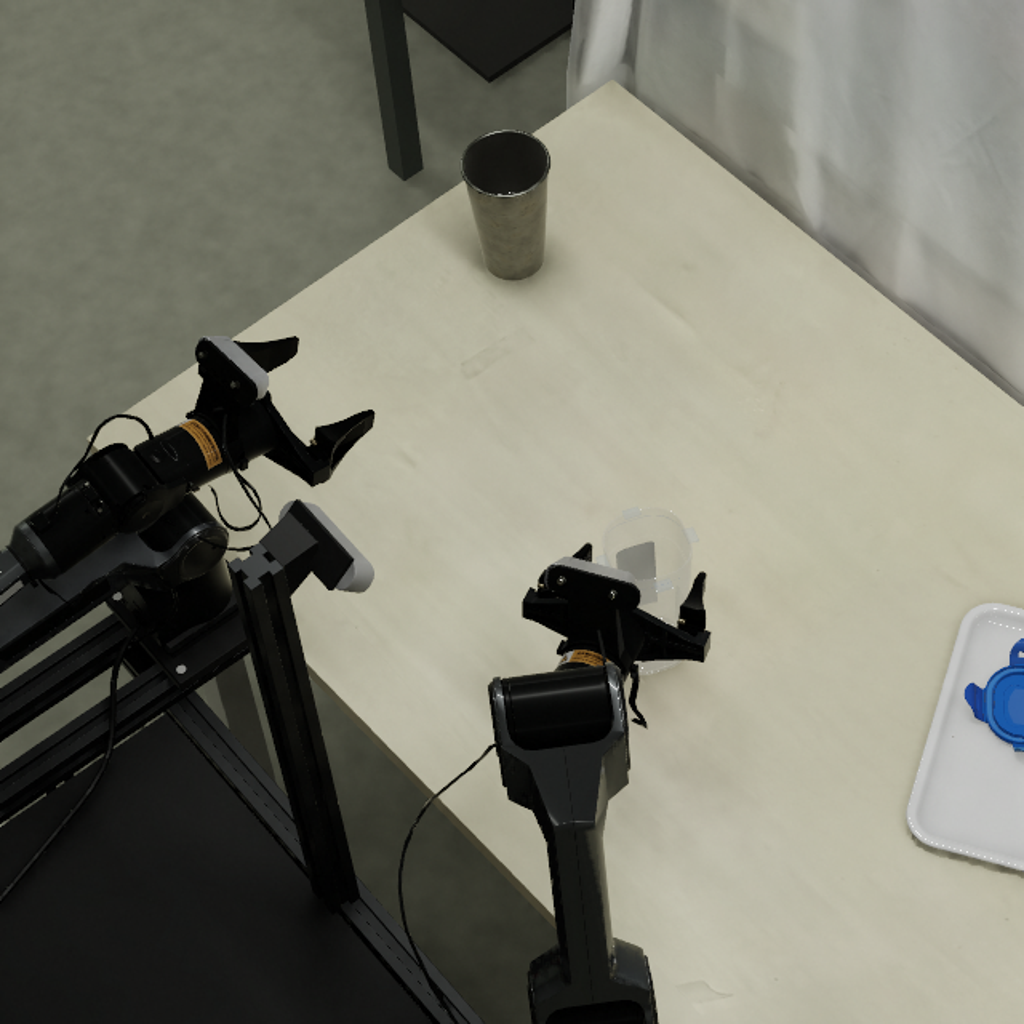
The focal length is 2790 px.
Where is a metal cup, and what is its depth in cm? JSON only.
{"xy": [503, 159], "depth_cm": 275.9}
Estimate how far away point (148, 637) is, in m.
2.516
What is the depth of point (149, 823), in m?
2.486
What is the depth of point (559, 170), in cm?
289.1
